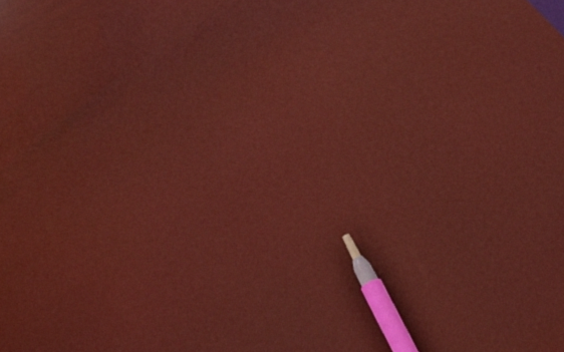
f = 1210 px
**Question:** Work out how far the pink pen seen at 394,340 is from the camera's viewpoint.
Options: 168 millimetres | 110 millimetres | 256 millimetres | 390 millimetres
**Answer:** 390 millimetres

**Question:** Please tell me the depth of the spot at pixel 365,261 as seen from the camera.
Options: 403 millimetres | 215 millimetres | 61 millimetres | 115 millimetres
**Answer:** 403 millimetres

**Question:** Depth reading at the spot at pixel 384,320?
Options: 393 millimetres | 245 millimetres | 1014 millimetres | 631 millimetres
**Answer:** 393 millimetres

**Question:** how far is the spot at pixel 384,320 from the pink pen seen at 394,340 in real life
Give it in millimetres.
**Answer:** 7 millimetres

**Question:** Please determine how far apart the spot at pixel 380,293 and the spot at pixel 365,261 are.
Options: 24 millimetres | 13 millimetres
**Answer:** 13 millimetres

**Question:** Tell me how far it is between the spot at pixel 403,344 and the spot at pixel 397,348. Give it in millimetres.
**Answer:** 2 millimetres

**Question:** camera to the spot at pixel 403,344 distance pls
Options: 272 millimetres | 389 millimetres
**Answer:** 389 millimetres

